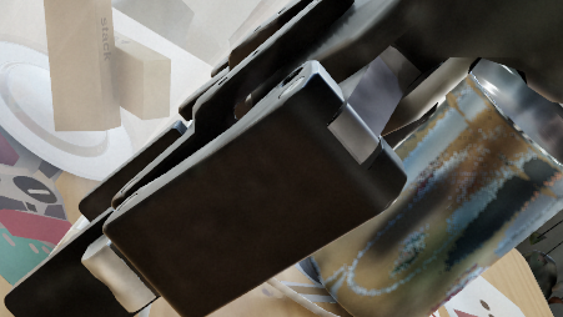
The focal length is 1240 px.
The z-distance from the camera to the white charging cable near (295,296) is 0.544m.
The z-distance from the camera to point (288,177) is 0.221m.
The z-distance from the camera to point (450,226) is 0.542m.
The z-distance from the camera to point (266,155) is 0.220m.
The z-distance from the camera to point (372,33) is 0.238m.
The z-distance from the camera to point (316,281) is 0.576m.
